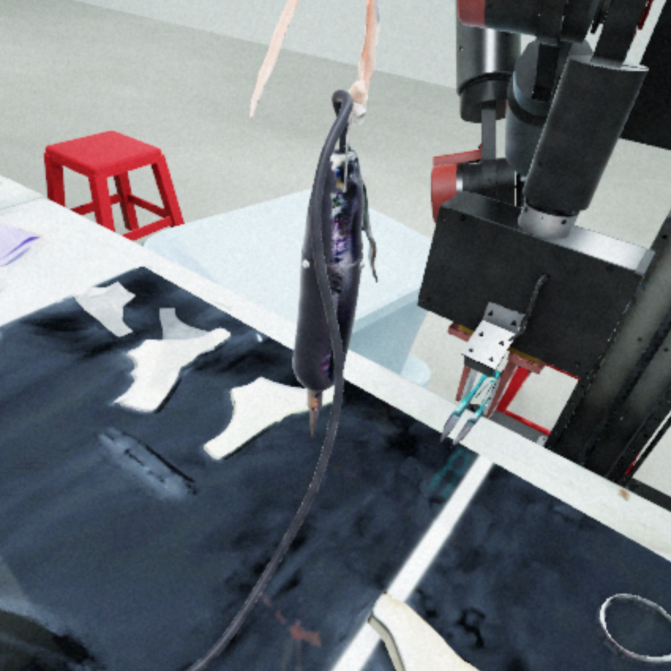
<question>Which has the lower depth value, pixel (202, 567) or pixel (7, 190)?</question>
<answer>Pixel (202, 567) is the nearer one.</answer>
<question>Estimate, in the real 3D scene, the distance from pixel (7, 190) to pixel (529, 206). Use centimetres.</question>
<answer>~85.8 cm</answer>
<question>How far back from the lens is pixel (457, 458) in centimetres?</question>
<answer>It's roughly 48.3 cm from the lens.</answer>
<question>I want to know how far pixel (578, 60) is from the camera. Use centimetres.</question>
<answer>I'd say 30.5 cm.</answer>
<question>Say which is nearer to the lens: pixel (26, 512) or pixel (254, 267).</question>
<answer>That would be pixel (26, 512).</answer>
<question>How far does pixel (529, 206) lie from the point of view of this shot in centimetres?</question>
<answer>35.6 cm from the camera.</answer>
